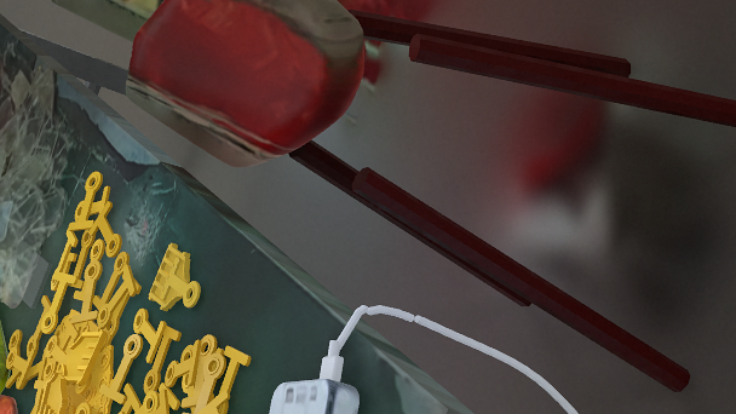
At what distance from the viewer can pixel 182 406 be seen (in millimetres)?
1281

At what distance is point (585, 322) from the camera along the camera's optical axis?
1851 mm

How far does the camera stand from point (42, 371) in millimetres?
1493

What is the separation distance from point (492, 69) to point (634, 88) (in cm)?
16.2

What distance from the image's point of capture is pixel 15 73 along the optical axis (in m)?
1.751

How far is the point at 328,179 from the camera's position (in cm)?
190.2

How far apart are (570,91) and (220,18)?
0.361m

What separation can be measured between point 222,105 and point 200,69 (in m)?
0.044

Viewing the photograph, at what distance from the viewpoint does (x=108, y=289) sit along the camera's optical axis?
144.5cm

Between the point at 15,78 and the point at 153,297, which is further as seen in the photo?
the point at 15,78

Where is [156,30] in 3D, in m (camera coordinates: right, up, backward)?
(-0.215, 0.179, -1.796)

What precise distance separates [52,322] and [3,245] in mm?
149

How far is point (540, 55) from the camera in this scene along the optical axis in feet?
6.671

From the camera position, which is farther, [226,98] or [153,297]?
[226,98]

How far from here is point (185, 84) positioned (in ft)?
5.875

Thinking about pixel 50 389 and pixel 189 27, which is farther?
pixel 189 27

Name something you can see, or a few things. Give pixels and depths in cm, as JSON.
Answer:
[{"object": "white charging cable", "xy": [333, 372], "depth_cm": 112.7}, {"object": "red stool", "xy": [251, 75], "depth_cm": 175.9}]

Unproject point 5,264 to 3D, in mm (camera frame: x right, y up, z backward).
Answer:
(-330, -52, -1608)
